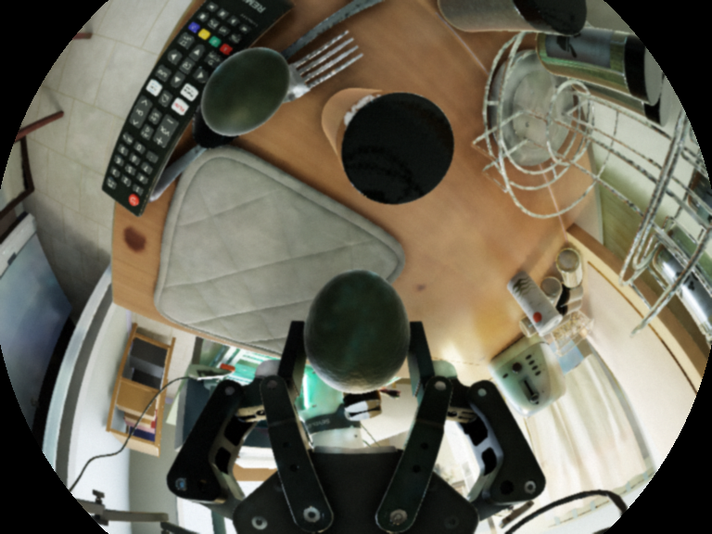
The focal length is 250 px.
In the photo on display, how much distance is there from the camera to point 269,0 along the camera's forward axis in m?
0.071

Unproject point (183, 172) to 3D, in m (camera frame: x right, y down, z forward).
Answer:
(-0.121, -0.066, 0.138)

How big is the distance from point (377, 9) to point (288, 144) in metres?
0.112

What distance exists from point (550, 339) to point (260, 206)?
0.901 m

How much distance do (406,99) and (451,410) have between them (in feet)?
0.403

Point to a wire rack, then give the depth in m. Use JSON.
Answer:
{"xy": [531, 101], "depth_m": 0.141}

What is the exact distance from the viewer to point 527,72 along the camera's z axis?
0.408 ft

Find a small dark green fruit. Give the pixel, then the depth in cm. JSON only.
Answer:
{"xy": [226, 94], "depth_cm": 8.1}

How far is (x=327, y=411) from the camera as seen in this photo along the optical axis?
0.464 m

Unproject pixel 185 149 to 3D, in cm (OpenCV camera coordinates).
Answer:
(-11.8, -8.1, 13.3)

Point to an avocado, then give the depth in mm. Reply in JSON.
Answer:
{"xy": [337, 344], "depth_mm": 104}

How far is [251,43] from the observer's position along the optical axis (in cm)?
8.7

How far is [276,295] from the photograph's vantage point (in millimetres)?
230

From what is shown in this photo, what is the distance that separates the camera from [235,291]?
0.710ft

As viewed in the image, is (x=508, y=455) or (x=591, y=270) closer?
(x=508, y=455)

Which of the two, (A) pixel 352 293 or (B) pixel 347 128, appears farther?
(A) pixel 352 293

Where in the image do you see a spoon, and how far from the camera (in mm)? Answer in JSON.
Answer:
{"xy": [332, 20], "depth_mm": 91}

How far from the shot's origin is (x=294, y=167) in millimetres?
164

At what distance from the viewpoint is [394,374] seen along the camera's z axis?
4.80 inches

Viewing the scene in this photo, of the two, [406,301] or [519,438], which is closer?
[519,438]

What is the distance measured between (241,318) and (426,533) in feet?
0.809
